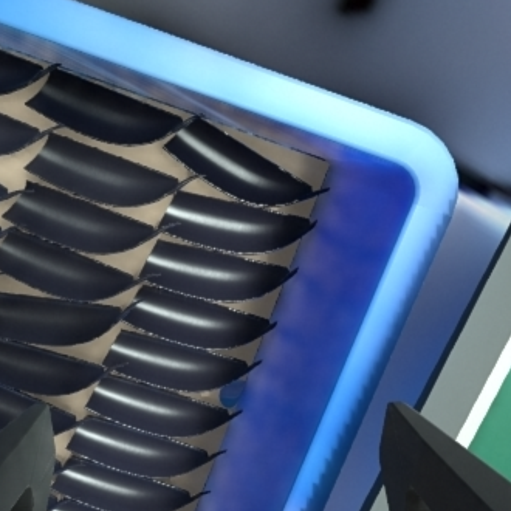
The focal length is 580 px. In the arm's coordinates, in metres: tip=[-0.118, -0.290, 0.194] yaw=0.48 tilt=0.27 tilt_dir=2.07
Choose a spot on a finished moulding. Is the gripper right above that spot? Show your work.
Finished moulding: pixel (123, 494)
Spot straight below the gripper: (212, 211)
Error right in the picture ≈ -0.066 m
Error up in the picture ≈ -0.218 m
Picture right, in the arm's axes = (cos(yaw), sin(yaw)) = (cos(0.48), sin(0.48)) = (0.887, 0.462)
Picture up, in the arm's axes = (-sin(yaw), cos(yaw)) = (-0.462, 0.887)
Move = error right × picture right + error up × picture up = -0.066 × (0.887, 0.462) + (-0.218) × (-0.462, 0.887) = (0.042, -0.224) m
New position = tip + move = (-0.118, -0.290) + (0.042, -0.224) = (-0.076, -0.514) m
Distance to move = √(0.042² + (-0.224)²) = 0.228 m
Lined up (within 0.02 m)? 0.228 ≥ 0.02, so no
